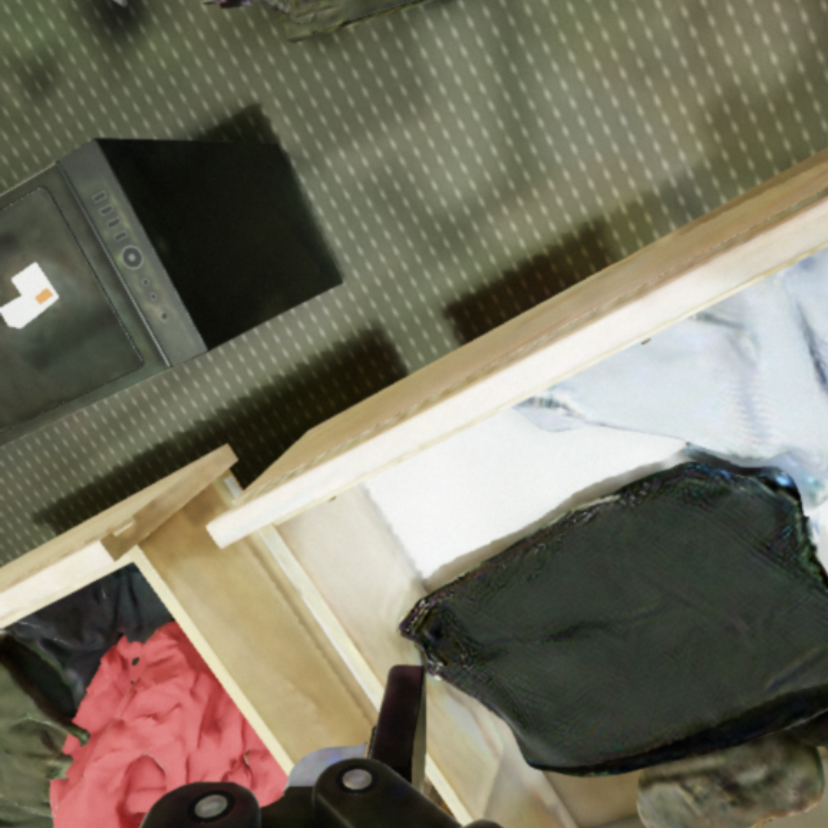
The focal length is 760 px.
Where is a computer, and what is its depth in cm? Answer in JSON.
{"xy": [198, 217], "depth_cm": 86.5}
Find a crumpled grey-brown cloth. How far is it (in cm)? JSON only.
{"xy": [769, 787], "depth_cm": 59.7}
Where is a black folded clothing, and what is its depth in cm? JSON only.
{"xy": [758, 627], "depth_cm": 60.0}
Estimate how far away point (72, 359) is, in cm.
81.9
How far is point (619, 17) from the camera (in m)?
1.029
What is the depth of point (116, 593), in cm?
73.5
